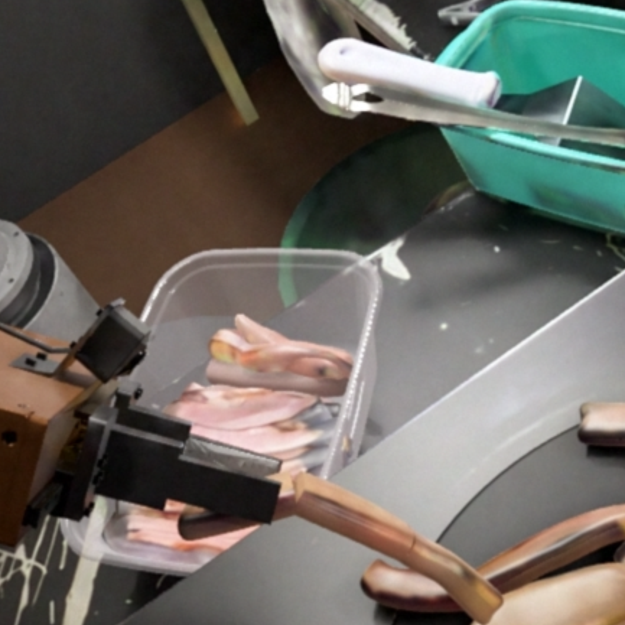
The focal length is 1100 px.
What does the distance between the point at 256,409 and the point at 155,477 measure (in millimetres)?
326

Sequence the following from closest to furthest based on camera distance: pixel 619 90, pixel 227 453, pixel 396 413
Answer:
1. pixel 227 453
2. pixel 396 413
3. pixel 619 90

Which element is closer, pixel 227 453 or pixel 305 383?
pixel 227 453

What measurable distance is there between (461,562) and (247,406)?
1.069 ft

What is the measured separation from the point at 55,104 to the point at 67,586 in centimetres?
169.3

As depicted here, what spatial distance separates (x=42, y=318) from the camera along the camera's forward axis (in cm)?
105.3

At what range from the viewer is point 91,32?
2.224m

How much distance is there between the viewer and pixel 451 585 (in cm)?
42.4

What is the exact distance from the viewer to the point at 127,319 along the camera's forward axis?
42.1cm

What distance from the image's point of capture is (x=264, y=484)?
412 millimetres

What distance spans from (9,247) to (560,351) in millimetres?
640

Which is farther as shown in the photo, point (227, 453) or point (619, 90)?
point (619, 90)

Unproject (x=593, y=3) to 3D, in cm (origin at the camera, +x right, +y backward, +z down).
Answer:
(23.1, -89.9, -25.3)

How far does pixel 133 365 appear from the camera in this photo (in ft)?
1.387

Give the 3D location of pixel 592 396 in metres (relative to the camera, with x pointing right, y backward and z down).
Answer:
(0.143, -0.561, 0.043)

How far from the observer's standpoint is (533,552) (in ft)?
1.623

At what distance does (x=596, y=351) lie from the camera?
57.8 cm
